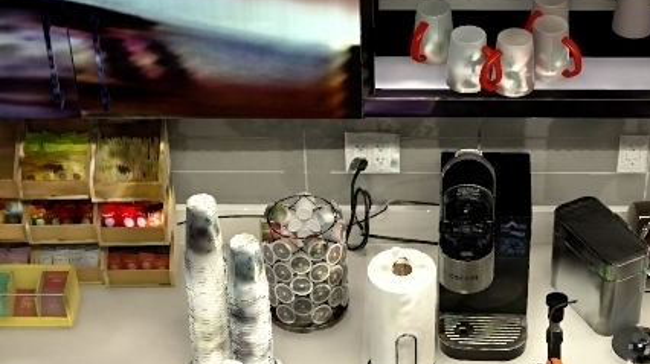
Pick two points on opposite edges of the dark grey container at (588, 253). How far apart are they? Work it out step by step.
True size ≈ 28.7 cm
Opposite edges: (553, 216), (641, 309)
Size in pixels = sqrt((641 - 553)^2 + (309 - 216)^2) = 128 px
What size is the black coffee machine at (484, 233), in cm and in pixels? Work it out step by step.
True size ≈ 36.2 cm
Opposite edges: (482, 311), (487, 152)
Size in pixels = sqrt((487 - 482)^2 + (311 - 152)^2) = 159 px
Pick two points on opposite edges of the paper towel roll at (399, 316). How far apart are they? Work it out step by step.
True size ≈ 13.8 cm
Opposite edges: (369, 316), (434, 316)
Size in pixels = 434 - 369 = 65 px
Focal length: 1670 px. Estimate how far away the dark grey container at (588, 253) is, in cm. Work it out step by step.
Distance from the camera = focal length * true size / size in pixels = 1670 * 28.7 / 128 = 374.4 cm
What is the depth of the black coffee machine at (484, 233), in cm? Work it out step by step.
Distance from the camera = focal length * true size / size in pixels = 1670 * 36.2 / 159 = 380.2 cm
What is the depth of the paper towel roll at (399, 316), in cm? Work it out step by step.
Distance from the camera = focal length * true size / size in pixels = 1670 * 13.8 / 65 = 354.6 cm
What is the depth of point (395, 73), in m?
3.458
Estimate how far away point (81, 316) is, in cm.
386.7
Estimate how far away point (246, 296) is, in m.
3.513
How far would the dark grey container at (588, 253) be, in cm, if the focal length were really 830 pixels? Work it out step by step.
Distance from the camera = focal length * true size / size in pixels = 830 * 28.7 / 128 = 186.1 cm
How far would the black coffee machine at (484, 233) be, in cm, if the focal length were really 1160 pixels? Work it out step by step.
Distance from the camera = focal length * true size / size in pixels = 1160 * 36.2 / 159 = 264.1 cm
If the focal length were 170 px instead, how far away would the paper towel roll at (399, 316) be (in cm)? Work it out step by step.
Distance from the camera = focal length * true size / size in pixels = 170 * 13.8 / 65 = 36.1 cm
